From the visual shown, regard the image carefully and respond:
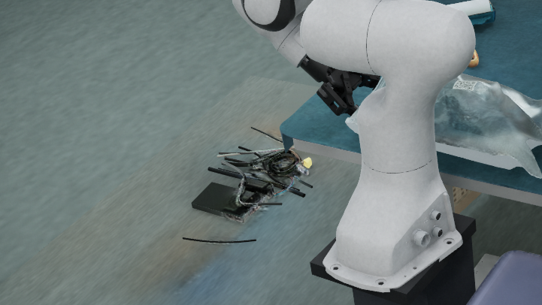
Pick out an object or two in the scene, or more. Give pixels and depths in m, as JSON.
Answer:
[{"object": "black case", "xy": [228, 200], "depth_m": 3.196}, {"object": "power supply", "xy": [266, 190], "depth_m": 3.194}]

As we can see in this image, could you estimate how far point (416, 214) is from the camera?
5.317 feet

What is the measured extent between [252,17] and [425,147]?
1.412 feet

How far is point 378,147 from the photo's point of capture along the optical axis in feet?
5.24

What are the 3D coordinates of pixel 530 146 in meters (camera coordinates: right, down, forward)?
(0.417, -0.010, 1.797)

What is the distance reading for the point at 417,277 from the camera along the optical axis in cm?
161.6

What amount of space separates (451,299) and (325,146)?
40.3cm

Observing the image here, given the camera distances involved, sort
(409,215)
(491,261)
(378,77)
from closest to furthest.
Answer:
(409,215) → (378,77) → (491,261)

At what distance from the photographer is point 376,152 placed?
160.5cm

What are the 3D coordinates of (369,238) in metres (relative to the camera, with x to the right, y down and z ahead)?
(0.142, 0.124, 1.613)

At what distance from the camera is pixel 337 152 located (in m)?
2.00

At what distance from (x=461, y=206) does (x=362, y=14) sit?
60.01 inches

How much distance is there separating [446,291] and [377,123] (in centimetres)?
31.9

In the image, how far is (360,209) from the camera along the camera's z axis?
64.49 inches

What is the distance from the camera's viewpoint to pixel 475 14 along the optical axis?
229.1 cm

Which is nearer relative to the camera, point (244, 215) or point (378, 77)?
point (378, 77)

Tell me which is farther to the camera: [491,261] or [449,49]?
[491,261]

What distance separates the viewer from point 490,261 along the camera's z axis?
9.074 feet
